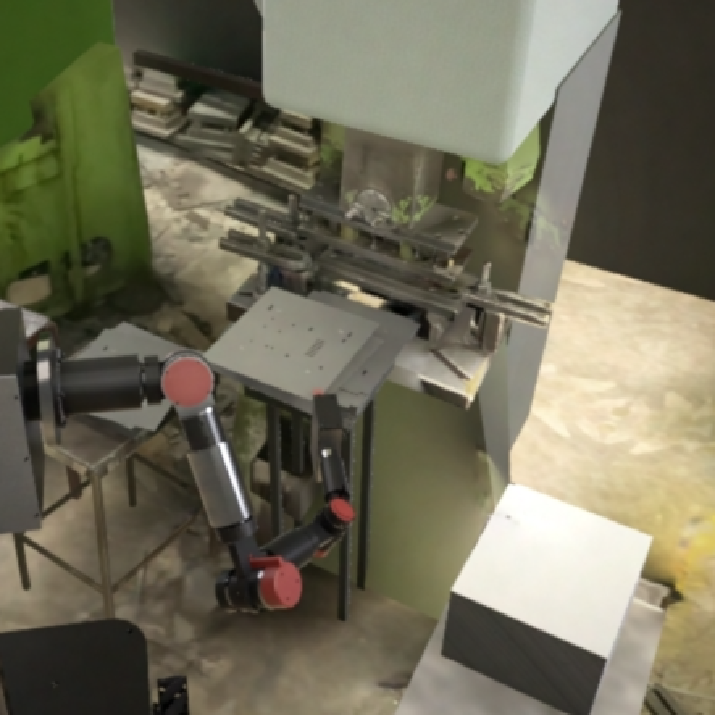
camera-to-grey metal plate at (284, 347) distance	7.0 feet.
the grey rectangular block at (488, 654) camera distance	5.9 feet.
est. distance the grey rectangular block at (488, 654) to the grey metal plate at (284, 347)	2.3 feet.
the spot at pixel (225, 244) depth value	7.6 feet.
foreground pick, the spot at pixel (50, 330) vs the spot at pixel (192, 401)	The spot at pixel (192, 401).
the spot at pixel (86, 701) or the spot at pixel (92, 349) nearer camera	The spot at pixel (86, 701).
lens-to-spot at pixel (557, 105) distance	7.0 feet.
